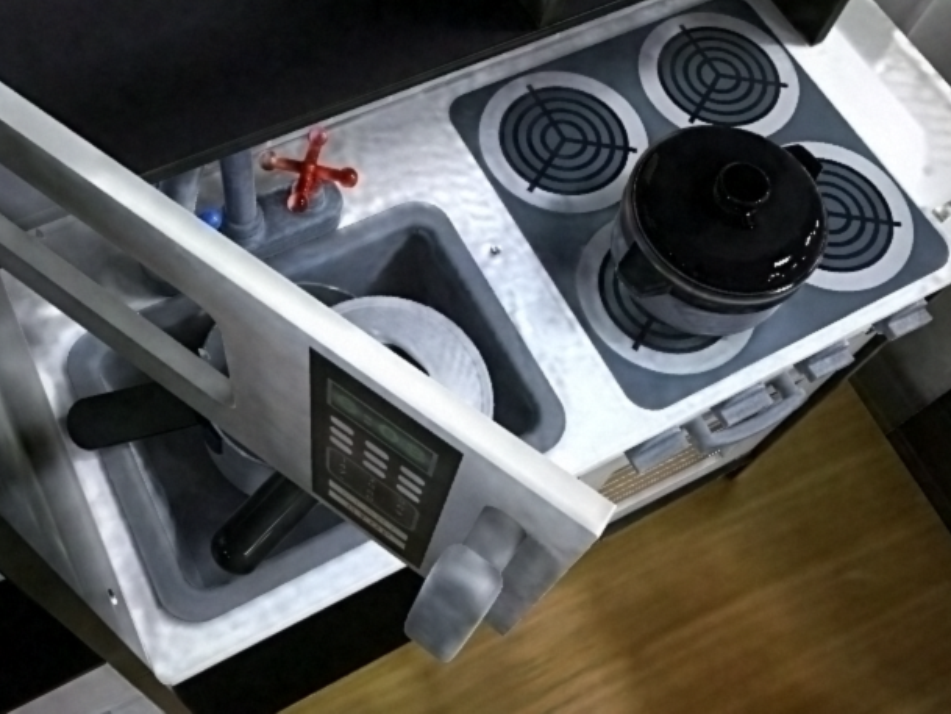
foreground pick, the microwave door @ (35, 225) vs the red cross tap handle @ (264, 161) ... microwave door
width across the black lid @ (722, 238) (cm) ... 12
